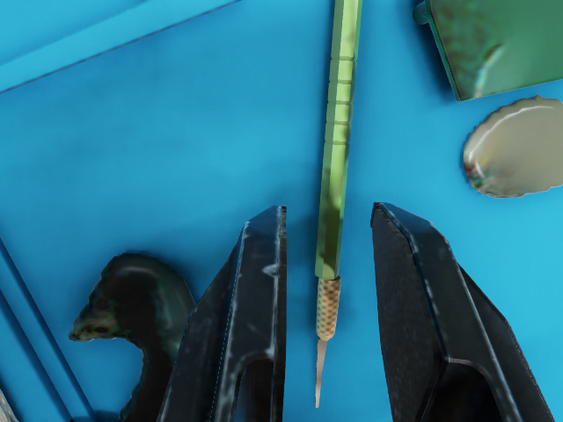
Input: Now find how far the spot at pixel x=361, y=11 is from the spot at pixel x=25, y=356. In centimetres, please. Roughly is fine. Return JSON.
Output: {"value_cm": 13}
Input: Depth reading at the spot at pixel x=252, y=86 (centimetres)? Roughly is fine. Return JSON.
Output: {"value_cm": 12}
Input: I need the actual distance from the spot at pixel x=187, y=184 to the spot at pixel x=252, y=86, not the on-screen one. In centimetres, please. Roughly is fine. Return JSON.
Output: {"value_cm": 3}
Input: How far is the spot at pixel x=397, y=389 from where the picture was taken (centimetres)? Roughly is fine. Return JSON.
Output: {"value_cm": 8}
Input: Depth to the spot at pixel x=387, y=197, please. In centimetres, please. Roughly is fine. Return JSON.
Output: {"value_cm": 13}
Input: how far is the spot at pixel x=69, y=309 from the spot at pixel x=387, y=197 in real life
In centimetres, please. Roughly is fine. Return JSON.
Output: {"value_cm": 9}
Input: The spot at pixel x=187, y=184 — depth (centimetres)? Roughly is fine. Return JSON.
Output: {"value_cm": 12}
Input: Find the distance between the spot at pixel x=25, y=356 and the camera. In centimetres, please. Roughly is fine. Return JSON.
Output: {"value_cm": 12}
